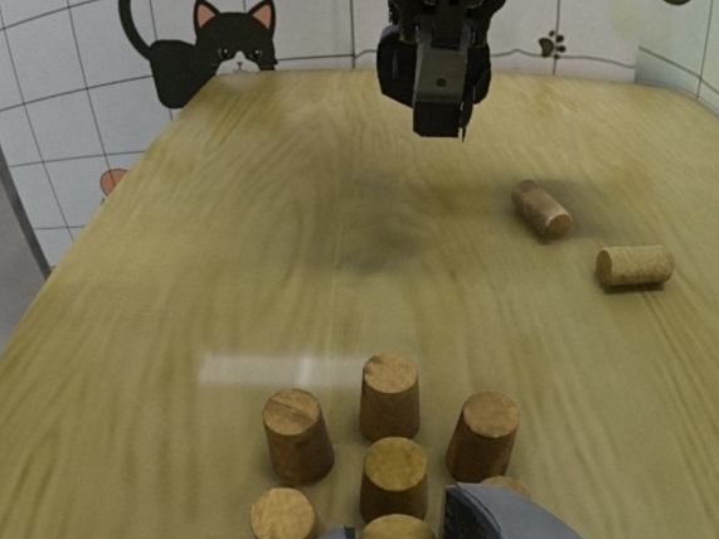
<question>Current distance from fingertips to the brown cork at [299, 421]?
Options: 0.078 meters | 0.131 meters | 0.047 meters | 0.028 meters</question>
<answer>0.047 meters</answer>
